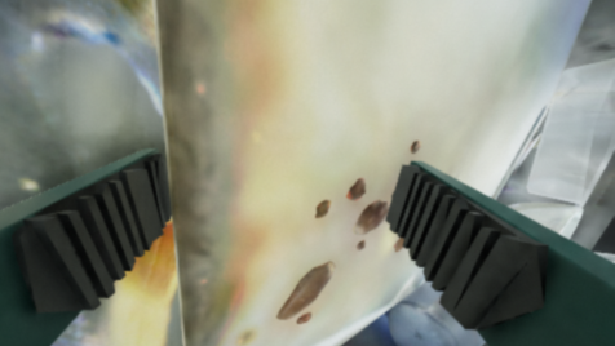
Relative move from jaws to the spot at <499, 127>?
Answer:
6.4 inches right, 0.1 inches up and 4.1 inches forward to reach the spot at <499, 127>.
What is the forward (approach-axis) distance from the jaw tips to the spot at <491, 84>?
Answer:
That'd be 2.9 inches.
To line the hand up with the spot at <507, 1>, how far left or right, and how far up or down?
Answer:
4.0 inches right and 2.6 inches up, then it's aligned.
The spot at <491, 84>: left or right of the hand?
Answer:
Right for the spot at <491, 84>.
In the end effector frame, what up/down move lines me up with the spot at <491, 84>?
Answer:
Jog 1.3 inches up.
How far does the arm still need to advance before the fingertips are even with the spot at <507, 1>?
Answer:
2.3 inches or so.
